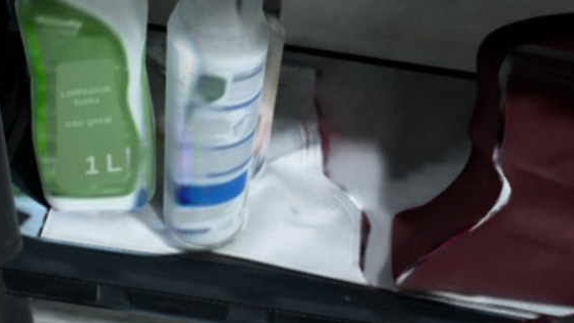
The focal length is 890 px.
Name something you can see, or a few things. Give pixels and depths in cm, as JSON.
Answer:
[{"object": "white cylindrical container", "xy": [228, 65], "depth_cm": 50.6}, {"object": "green plastic cleaner bottle", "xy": [114, 128], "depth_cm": 57.5}]

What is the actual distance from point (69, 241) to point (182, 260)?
0.267ft

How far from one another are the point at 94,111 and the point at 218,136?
0.082 meters

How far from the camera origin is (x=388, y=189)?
0.693 m

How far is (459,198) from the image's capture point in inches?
24.53

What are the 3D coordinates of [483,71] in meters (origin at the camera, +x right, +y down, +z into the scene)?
(0.137, -0.063, 0.618)

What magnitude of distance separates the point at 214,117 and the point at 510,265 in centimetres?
22.8

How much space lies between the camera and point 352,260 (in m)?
0.644

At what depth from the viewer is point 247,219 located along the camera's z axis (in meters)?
0.657

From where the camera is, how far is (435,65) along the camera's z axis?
2.736 ft

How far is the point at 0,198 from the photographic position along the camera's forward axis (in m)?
0.568

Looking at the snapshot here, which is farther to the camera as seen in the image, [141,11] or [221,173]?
[221,173]

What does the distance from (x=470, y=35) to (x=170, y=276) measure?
1.196ft

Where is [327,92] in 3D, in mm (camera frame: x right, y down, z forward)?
(34, -59, 756)

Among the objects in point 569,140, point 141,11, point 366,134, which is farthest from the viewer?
point 366,134

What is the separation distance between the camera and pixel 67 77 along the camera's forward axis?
0.537 metres

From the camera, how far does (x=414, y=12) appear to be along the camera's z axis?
792 millimetres

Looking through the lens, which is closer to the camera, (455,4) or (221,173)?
(221,173)
